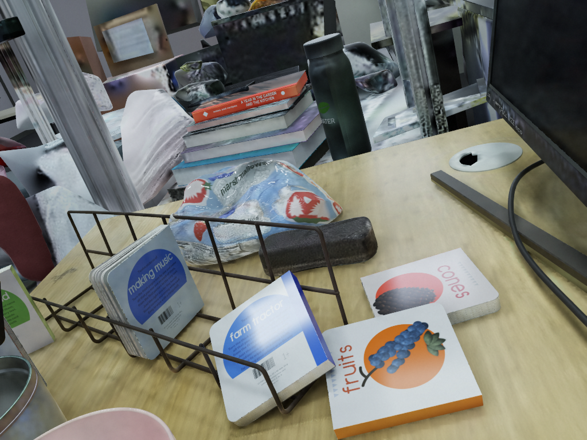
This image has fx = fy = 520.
How far does the camera sit from the small white book near <395, 370>?
Answer:
0.371 metres.
At what distance from the camera does the wire rack near <280, 407> appear?
Answer:
0.378 metres.
The small white book near <395, 370> to the stacked book near <274, 139>, how far?
Answer:
0.667 metres.
Report the point-to-point distance between point <404, 244> and the wire rack near <280, 407>.
Answer:
0.247 metres.
I wonder if point <404, 244> is further away from the camera than the stacked book near <274, 139>.
Answer:
No.
